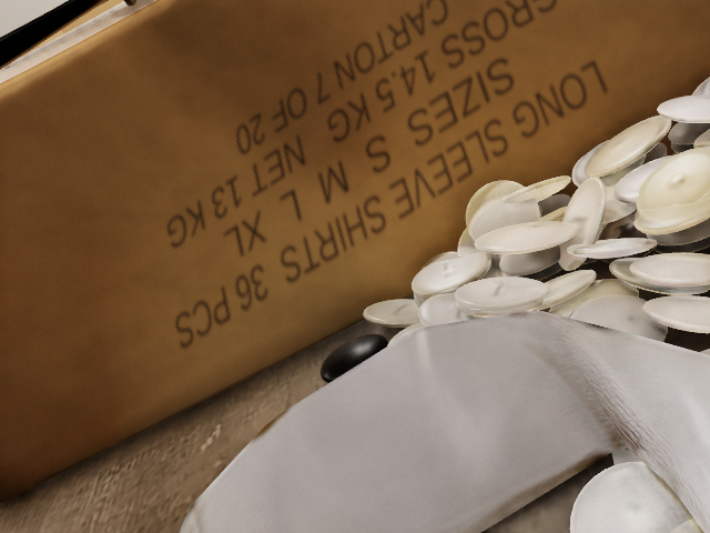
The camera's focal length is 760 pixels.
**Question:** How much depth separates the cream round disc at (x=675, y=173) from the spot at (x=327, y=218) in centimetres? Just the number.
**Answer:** 7.9

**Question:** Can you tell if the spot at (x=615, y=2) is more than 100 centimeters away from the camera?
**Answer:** no

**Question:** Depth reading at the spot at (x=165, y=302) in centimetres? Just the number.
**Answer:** 42.2

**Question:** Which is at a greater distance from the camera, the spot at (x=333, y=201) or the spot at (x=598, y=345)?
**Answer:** spot at (x=333, y=201)

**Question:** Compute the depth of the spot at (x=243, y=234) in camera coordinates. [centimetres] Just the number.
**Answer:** 41.4

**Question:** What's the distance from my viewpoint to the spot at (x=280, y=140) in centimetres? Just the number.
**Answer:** 39.8

